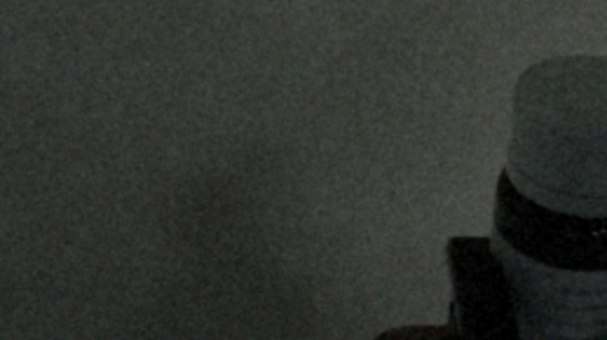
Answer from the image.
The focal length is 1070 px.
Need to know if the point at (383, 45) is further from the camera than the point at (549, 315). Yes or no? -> Yes.
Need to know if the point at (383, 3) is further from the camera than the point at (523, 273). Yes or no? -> Yes.
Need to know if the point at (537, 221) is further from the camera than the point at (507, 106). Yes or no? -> No.
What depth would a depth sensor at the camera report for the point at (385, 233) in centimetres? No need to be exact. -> 34 centimeters or so.
